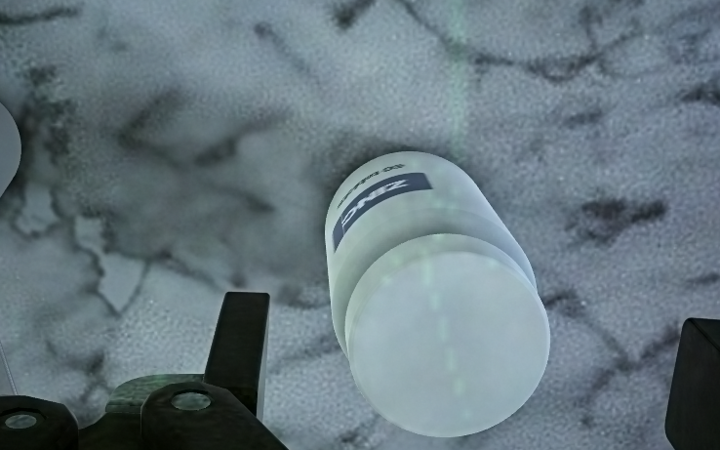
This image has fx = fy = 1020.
How much distance lies between pixel (123, 41) and pixel (385, 275), point to point, in cm? Leave out the unit.
Answer: 12.7
Let me know the depth of pixel (552, 28). [cm] Leave out the unit.
Answer: 31.2
Along the viewing direction, how far away is pixel (529, 87), in cm? Leave out the unit.
Answer: 31.6
Depth of pixel (380, 0) from the viewer, in cm? Leave out the unit.
Answer: 30.6
How much more distant than pixel (385, 275) is pixel (123, 41), in cm? Leave out the unit.
Answer: 7.6
how far away is pixel (404, 231) from the camera in this shot
[cm] Leave out the unit.
Answer: 24.8
How far is it from pixel (529, 87) over to pixel (380, 0), in cm? Leave out the unit.
Answer: 5.3
How far away does pixel (619, 53) sit from the point where this was shot, in cm? Leave out the unit.
Answer: 31.5
